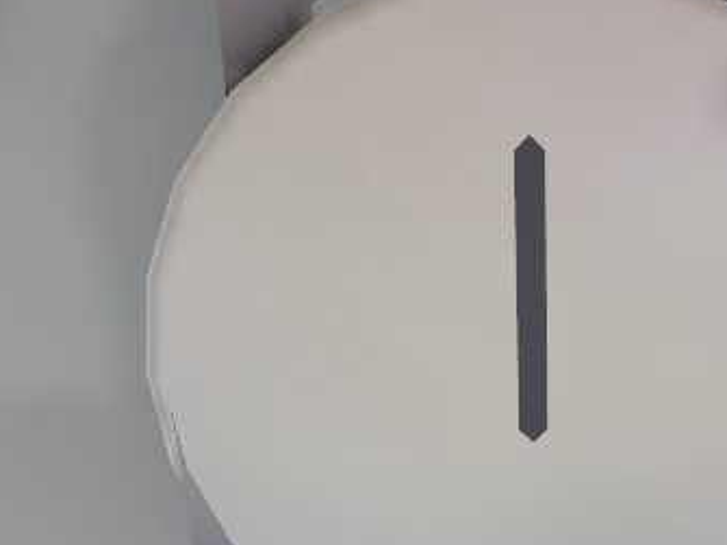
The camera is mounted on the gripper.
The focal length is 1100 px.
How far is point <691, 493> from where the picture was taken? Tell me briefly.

Measured from the camera, point <691, 493> is 0.085 metres away.

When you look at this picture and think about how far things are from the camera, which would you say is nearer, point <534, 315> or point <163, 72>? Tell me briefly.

Comparing point <534, 315> with point <163, 72>, the nearer to the camera is point <534, 315>.

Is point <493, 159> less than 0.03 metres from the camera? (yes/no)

No

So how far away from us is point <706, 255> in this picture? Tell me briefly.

From where the picture was taken, point <706, 255> is about 0.080 metres away.

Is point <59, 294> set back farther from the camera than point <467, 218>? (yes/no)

Yes

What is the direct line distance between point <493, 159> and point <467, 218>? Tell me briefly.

From point <493, 159> to point <467, 218> it is 0.005 metres.

